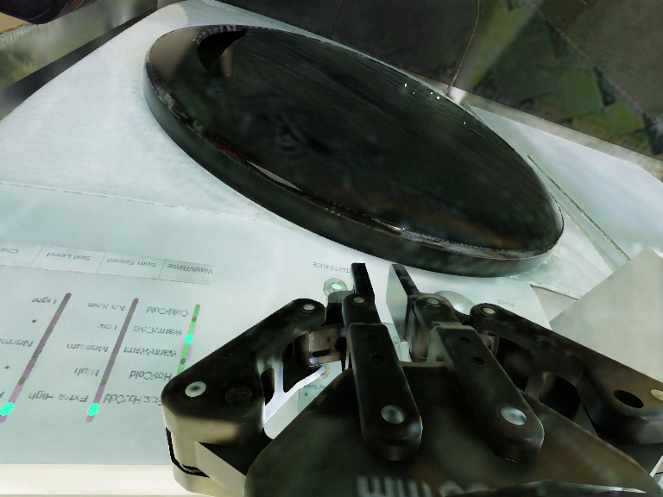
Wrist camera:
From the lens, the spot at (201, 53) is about 44.6 centimetres away.
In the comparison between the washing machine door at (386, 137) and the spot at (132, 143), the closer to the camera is the spot at (132, 143).
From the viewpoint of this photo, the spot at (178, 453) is 8.0 centimetres away.
